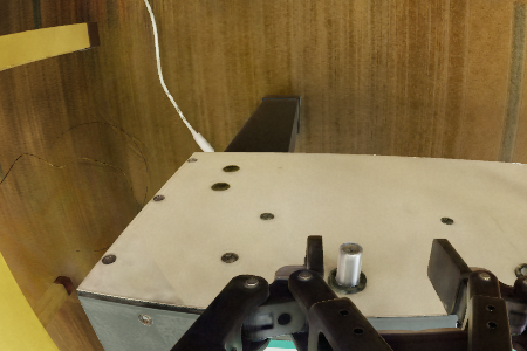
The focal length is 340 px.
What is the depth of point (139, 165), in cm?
111.4
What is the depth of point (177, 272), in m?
0.239
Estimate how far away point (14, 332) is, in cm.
54.2
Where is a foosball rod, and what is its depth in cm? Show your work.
Location: (349, 253)
Opposite edges: (347, 286), (351, 242)
Size in the image = √((351 - 347)² + (286 - 242)²) = 44 px
Real size ≈ 3.0 cm
Depth = focal length · real size / size in the image = 340 · 3.0 / 44 = 23.2 cm
